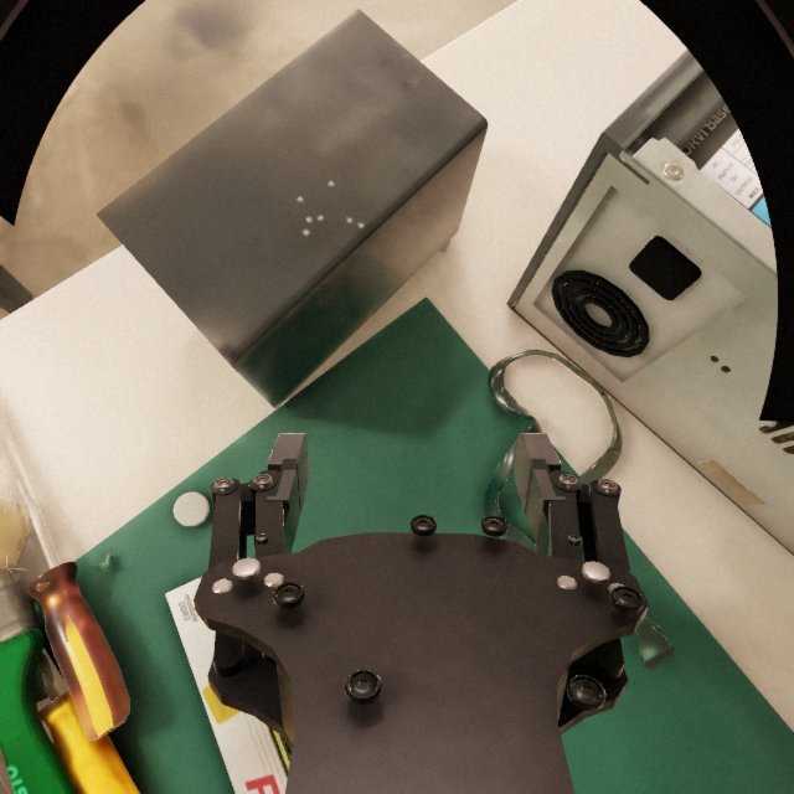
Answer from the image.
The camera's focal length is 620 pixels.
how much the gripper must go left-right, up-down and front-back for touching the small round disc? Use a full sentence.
The fingertips will meet the small round disc after a gripper-frame move of 12 cm left, 12 cm down and 13 cm forward.
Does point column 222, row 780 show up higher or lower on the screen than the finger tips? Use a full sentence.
In the photo, point column 222, row 780 appears lower than the finger tips.
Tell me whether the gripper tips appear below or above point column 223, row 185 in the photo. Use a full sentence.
The gripper tips appear below point column 223, row 185 in the photo.
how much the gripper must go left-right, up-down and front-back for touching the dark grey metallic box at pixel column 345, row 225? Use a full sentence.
The fingertips will meet the dark grey metallic box after a gripper-frame move of 3 cm left, 4 cm up and 13 cm forward.
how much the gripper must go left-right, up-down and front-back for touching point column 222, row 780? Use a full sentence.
The fingertips will meet point column 222, row 780 after a gripper-frame move of 10 cm left, 23 cm down and 3 cm forward.
